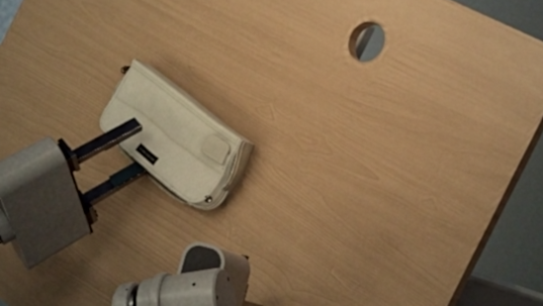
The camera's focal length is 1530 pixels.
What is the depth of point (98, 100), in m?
1.99
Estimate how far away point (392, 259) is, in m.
1.69
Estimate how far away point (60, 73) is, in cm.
203.7
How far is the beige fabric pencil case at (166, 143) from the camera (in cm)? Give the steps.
True span ≈ 10.3 cm
Endpoints: (147, 169), (198, 102)
Span in the image = √((198 − 147)² + (169 − 102)²) = 84 px
Distance from the camera = focal length × true span ÷ span in the image = 1530 × 10.3 ÷ 84 = 187.6 cm
